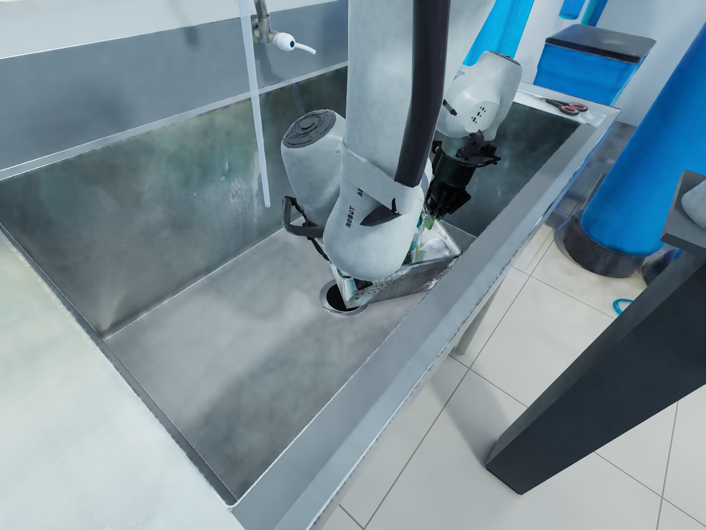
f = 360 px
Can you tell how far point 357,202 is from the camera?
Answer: 0.32 meters.
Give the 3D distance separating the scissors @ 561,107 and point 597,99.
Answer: 0.98 meters.
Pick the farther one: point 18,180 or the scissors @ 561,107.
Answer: The scissors @ 561,107.
